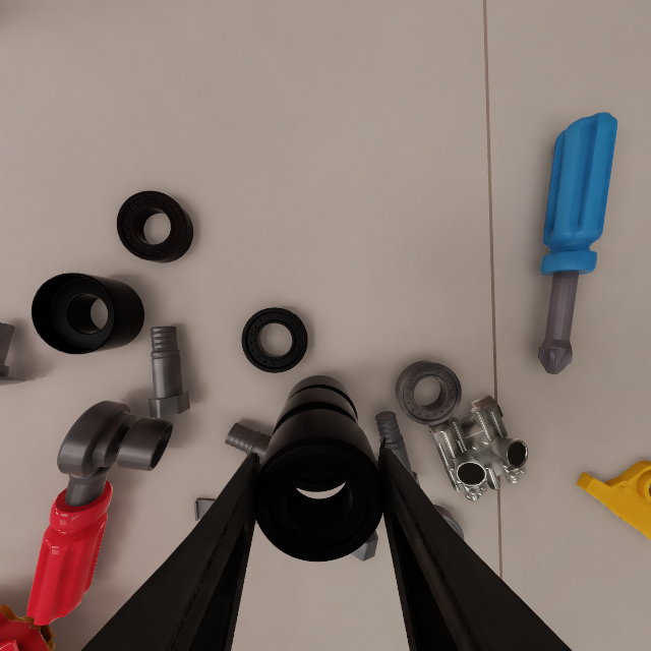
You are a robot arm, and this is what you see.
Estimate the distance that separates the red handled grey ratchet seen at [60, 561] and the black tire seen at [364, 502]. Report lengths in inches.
7.2 in
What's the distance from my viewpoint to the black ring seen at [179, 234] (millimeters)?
142 mm
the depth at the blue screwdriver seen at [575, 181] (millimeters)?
135 mm
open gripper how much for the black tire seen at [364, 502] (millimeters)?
43 mm
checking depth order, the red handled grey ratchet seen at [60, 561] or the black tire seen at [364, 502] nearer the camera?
the black tire
